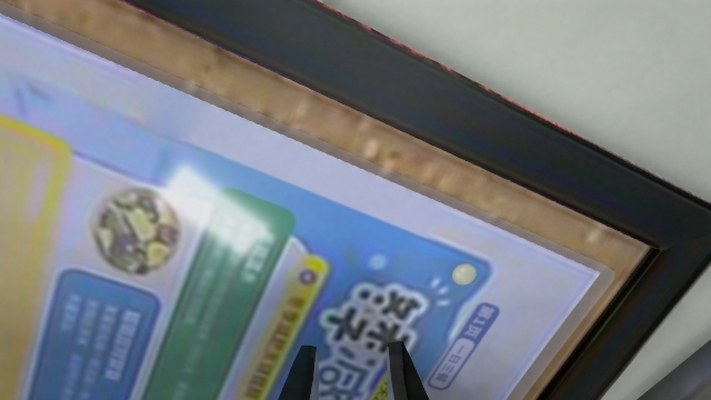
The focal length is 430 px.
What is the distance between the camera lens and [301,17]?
0.429 feet

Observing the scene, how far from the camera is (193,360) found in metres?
0.18

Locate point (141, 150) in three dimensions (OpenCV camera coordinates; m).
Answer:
(-0.072, -0.017, 0.145)

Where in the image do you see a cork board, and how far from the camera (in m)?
(512, 172), 0.155 m

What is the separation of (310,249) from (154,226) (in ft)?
0.19

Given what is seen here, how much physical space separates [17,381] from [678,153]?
28.5cm

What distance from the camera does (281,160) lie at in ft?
0.49

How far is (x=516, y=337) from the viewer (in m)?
0.19

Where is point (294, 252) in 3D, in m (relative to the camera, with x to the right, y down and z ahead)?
(-0.023, 0.020, 0.164)

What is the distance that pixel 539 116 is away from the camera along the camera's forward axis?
5.83 inches

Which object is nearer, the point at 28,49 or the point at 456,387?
the point at 28,49

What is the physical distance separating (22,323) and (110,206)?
64 millimetres

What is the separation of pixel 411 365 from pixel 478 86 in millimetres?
90

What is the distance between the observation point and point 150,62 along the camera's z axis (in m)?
0.14

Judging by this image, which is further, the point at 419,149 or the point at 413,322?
the point at 413,322

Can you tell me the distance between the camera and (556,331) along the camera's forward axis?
0.616ft

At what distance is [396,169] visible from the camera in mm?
156

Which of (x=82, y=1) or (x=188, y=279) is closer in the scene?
(x=82, y=1)
